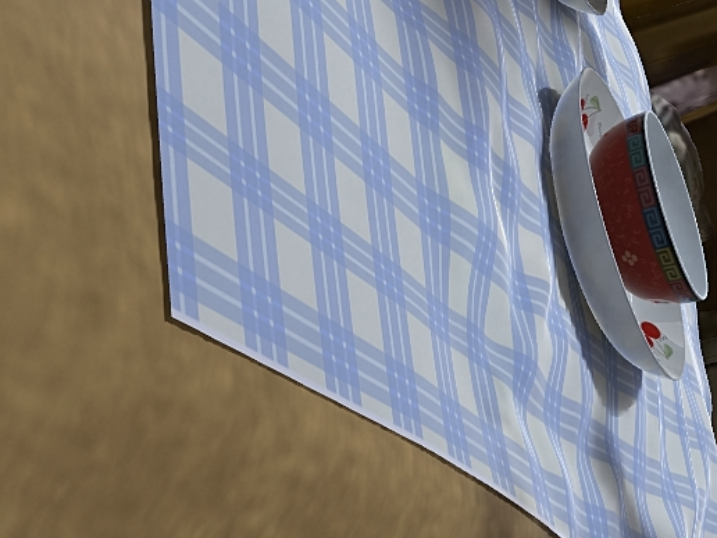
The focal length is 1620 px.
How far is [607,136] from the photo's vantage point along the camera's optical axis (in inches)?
36.08

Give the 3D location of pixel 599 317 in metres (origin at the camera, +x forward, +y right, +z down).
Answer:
(0.887, 0.133, 0.027)

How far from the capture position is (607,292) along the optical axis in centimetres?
86.4

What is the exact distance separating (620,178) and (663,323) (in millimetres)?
141

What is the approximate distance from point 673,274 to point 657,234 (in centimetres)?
2.7

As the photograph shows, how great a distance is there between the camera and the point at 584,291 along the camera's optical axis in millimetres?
887

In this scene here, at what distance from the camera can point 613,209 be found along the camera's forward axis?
2.923 ft

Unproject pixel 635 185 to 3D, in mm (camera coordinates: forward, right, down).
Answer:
(883, 153, -46)

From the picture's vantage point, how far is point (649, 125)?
0.955 m

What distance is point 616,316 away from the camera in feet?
2.855

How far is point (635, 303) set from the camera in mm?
995

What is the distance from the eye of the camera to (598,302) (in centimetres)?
87.6
